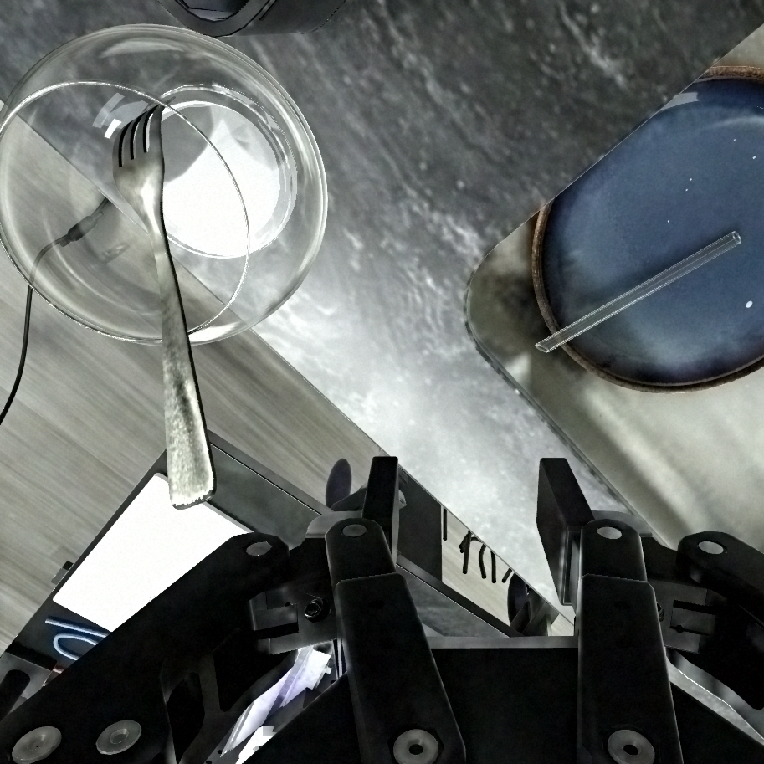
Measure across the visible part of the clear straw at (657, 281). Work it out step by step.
Physical span ≈ 15.5 cm
Edge pixels: (539, 349), (739, 235)
Span in pixels = √((739 - 539)² + (349 - 235)²) = 230 px
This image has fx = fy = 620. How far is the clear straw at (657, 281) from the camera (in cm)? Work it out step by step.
Depth = focal length · physical span / span in pixels = 620 · 15.5 / 230 = 41.8 cm
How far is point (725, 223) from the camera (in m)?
0.431
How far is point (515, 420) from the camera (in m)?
0.358
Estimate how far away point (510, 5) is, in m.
0.264
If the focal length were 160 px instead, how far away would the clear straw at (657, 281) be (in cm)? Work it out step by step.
Depth = focal length · physical span / span in pixels = 160 · 15.5 / 230 = 10.8 cm
